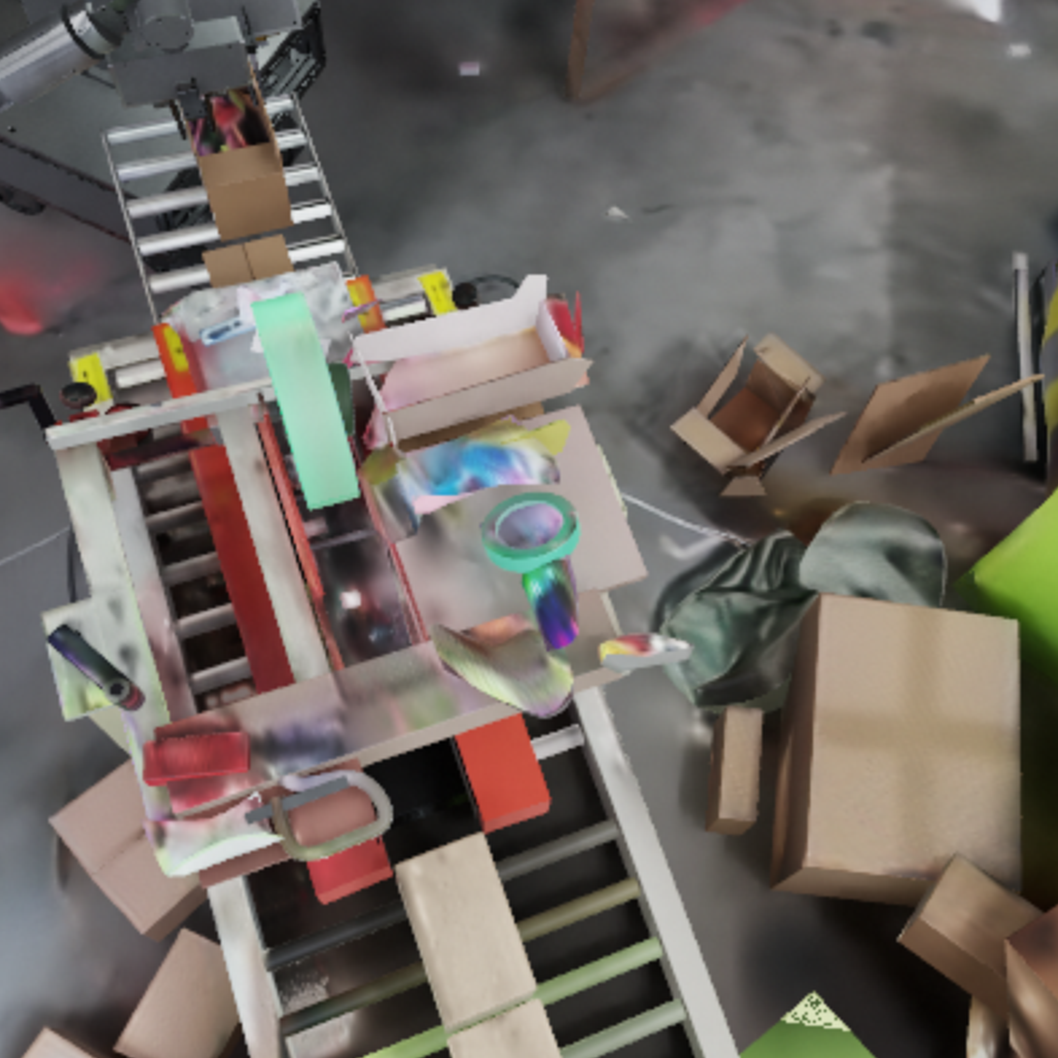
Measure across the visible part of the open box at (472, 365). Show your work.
True size ~ 12.7 cm
Edge pixels: (453, 312), (490, 414)
Apparent size = sqrt((490 - 453)**2 + (414 - 312)**2) = 109 px
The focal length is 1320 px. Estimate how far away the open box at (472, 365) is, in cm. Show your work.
Depth = focal length * true size / apparent size = 1320 * 12.7 / 109 = 153.8 cm
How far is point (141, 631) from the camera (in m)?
1.45
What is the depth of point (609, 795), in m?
1.69
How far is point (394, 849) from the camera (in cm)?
168.8
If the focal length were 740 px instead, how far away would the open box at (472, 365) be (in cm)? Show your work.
Depth = focal length * true size / apparent size = 740 * 12.7 / 109 = 86.2 cm
